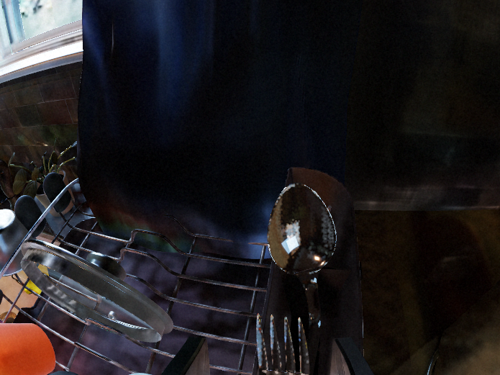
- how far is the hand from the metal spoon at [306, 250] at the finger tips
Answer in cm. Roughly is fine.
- 10 centimeters from the fingertips.
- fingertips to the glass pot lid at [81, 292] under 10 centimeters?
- no
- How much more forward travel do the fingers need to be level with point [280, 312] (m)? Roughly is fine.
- 0.10 meters along the approach axis.
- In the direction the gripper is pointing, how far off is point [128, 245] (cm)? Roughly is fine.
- That'd be 22 centimeters.
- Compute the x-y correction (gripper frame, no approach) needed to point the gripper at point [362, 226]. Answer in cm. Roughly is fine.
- The sideways and vertical offset from the gripper's axis to point [362, 226] is 13 centimeters to the right and 3 centimeters up.
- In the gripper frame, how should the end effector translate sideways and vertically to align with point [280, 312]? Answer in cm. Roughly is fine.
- Move 1 centimeter to the right and 2 centimeters down.
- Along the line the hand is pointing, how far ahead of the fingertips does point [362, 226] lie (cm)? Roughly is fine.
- Point [362, 226]: 31 centimeters.
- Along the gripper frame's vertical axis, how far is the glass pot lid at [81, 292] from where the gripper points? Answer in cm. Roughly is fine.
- The gripper should go 4 centimeters down.
